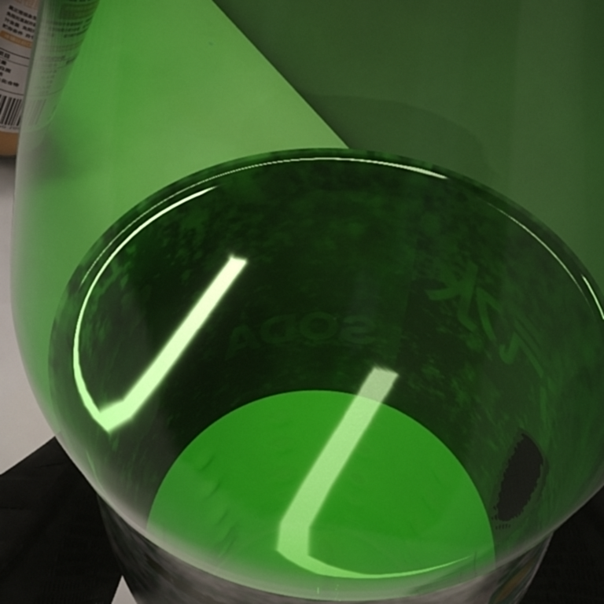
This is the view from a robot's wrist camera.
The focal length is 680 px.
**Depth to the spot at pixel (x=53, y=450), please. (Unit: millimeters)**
Roughly 94 millimeters.

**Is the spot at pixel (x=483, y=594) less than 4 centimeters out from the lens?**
no

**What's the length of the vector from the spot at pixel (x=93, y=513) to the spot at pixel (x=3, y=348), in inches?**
Estimated: 7 inches.

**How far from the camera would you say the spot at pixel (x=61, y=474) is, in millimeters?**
Its depth is about 87 millimeters.

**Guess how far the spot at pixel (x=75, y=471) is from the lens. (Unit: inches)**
Somewhere near 3 inches.

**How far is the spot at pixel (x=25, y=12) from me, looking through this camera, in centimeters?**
25 centimeters from the camera.

